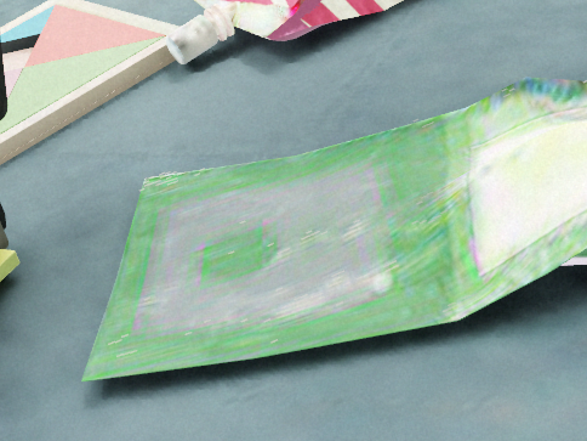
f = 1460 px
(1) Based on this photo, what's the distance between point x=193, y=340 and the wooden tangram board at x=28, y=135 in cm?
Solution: 19.7
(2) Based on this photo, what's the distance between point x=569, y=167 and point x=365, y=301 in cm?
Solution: 7.5
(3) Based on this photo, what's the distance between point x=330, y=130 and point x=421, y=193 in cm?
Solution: 7.9
